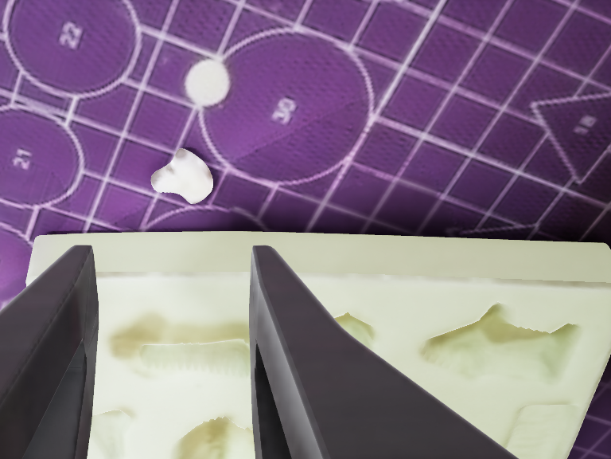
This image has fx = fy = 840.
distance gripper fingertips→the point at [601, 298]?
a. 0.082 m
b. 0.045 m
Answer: a. 0.082 m
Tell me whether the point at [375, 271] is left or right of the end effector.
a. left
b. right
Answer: b. right
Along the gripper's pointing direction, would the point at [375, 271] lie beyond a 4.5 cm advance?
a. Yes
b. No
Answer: b. No
